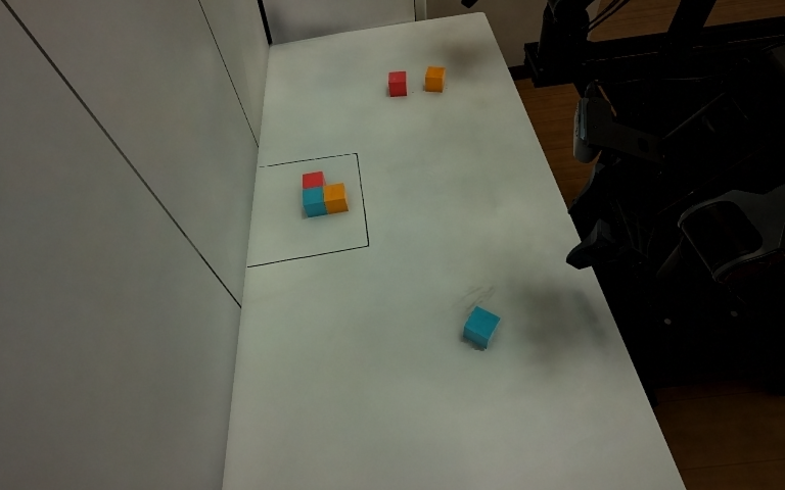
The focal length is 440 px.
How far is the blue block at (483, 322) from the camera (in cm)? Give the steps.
True span ≈ 5.3 cm
Edge pixels: (473, 341), (489, 312)
Span in the image = √((489 - 473)² + (341 - 312)²) = 33 px
Distance = focal length · true span / span in the image = 440 · 5.3 / 33 = 70.7 cm
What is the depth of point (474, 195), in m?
0.842
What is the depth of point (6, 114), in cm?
32.0
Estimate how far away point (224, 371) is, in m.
0.652
